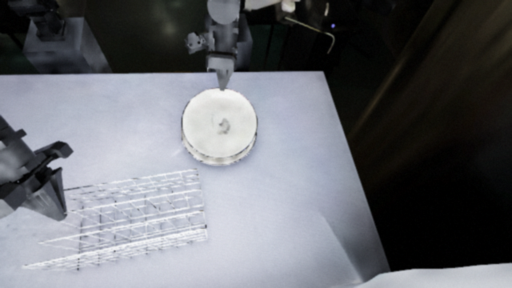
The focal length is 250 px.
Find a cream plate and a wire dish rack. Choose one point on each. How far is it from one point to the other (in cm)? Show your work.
Cream plate: pixel (210, 126), depth: about 61.5 cm
Wire dish rack: pixel (146, 222), depth: about 39.6 cm
Gap across the image: about 17.5 cm
Depth gap = 61.5 - 39.6 = 21.9 cm
Distance = sqrt(gap across the image^2 + depth gap^2) = sqrt(17.5^2 + 21.9^2) = 28.0 cm
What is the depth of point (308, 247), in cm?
53.3
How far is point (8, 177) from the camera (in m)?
0.338
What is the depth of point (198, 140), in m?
0.597
